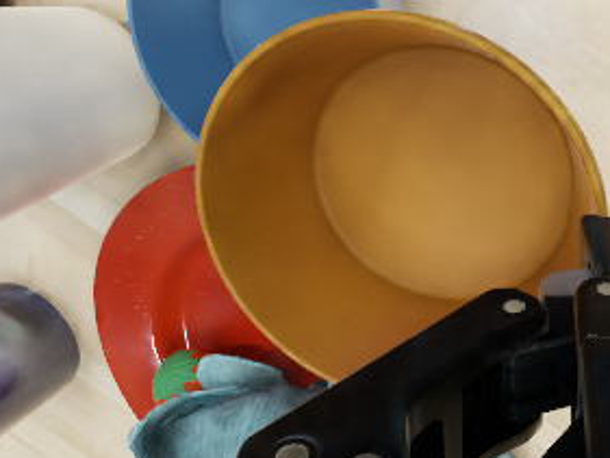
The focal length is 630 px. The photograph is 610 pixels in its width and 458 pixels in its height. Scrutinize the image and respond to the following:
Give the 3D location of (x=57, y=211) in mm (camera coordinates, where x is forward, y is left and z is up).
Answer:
(454, 144, 12)

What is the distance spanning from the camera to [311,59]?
0.187 metres

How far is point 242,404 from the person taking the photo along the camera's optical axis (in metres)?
0.378

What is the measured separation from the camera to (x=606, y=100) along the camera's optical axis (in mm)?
254

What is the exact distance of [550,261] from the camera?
0.658ft

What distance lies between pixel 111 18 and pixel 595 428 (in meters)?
0.353

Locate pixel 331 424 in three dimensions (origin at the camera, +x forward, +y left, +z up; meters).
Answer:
(0.089, -0.005, -0.026)

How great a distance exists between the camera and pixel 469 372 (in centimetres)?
9.8

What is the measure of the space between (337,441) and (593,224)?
8.8 cm

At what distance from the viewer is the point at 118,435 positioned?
52.6cm

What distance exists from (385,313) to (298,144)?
0.219 ft

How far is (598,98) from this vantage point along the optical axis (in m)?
0.255

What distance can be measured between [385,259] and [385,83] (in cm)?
6.6

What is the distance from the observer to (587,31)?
24.7 cm
